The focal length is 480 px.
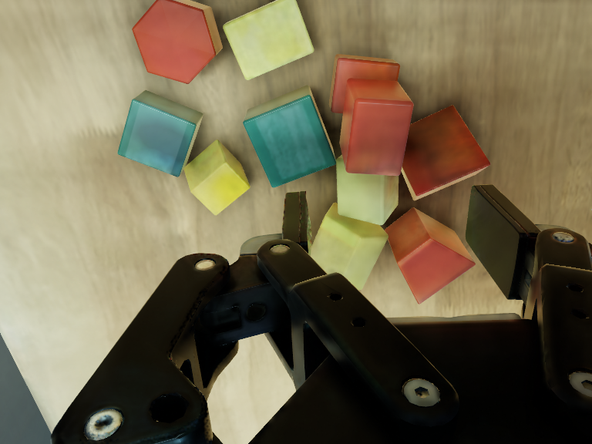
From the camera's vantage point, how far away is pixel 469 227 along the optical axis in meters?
0.167

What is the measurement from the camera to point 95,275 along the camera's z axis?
0.319 metres

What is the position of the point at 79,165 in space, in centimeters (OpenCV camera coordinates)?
(-12.7, -3.3, 28.4)

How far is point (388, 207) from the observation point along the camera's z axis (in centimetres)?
26.0

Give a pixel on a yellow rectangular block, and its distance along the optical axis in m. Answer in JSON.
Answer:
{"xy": [251, 35], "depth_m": 0.235}

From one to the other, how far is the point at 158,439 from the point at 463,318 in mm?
63

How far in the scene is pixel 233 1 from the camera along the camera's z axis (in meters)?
0.246

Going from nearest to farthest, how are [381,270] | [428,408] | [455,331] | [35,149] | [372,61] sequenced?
[428,408] < [455,331] < [372,61] < [35,149] < [381,270]

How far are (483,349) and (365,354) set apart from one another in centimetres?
2.5

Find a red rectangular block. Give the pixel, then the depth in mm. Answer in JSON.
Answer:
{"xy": [368, 136], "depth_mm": 222}

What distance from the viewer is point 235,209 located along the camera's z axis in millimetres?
298

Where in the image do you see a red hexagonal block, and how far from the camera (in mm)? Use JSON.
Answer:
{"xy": [175, 36], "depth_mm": 226}

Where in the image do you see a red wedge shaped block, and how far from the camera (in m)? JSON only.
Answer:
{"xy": [449, 140], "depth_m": 0.259}

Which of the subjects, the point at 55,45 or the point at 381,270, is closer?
the point at 55,45

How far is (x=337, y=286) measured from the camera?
9.9cm

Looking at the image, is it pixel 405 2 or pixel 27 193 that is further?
pixel 27 193

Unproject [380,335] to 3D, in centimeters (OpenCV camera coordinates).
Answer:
(1.5, 2.0, 8.5)

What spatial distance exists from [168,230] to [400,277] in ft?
0.509

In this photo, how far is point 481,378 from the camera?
0.083 meters

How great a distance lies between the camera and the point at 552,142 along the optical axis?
282mm

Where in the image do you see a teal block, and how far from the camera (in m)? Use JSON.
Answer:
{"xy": [172, 137], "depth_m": 0.251}

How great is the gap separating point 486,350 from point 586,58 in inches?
9.40
